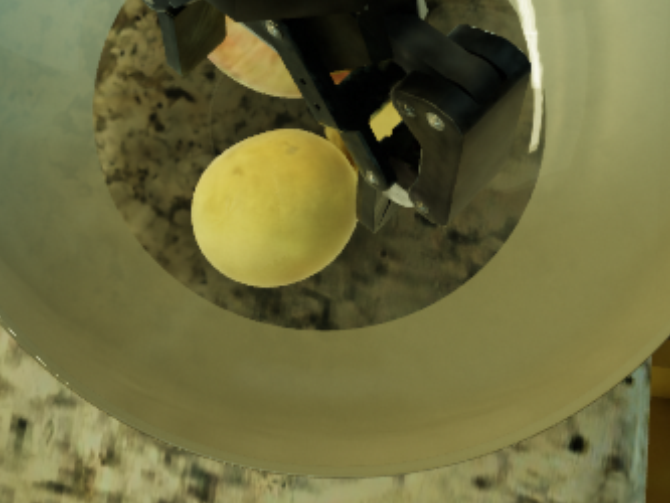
By my estimate, the spot at pixel (656,443) is 27.7 inches from the camera.
Seen from the camera, the lemon at (292,176) lies at a depth of 18.7 inches.
From the lens, the spot at pixel (351,97) is about 14.3 inches away.
